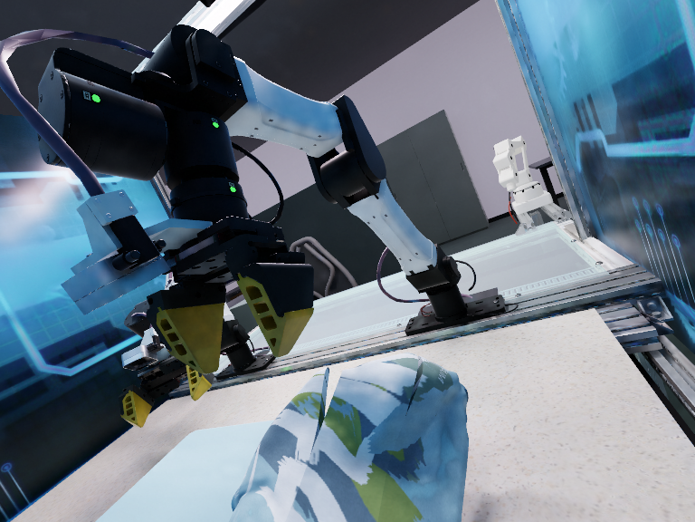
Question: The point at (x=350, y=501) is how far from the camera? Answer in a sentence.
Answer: The image puts the point at (x=350, y=501) at a depth of 242 millimetres.

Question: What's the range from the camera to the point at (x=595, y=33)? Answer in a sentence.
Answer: The image puts the point at (x=595, y=33) at a depth of 404 millimetres.

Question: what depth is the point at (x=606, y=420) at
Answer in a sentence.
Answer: The point at (x=606, y=420) lies at roughly 312 millimetres from the camera.

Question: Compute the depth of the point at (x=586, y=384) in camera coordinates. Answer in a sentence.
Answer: The distance from the camera to the point at (x=586, y=384) is 362 millimetres.

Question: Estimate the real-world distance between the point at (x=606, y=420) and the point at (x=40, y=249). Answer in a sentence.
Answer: The actual distance between the point at (x=606, y=420) and the point at (x=40, y=249) is close to 1239 millimetres.

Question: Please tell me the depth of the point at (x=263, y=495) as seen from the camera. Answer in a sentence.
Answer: In camera coordinates, the point at (x=263, y=495) has a depth of 247 millimetres.

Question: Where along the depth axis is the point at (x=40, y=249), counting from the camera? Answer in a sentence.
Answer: Measured from the camera, the point at (x=40, y=249) is 889 millimetres away.

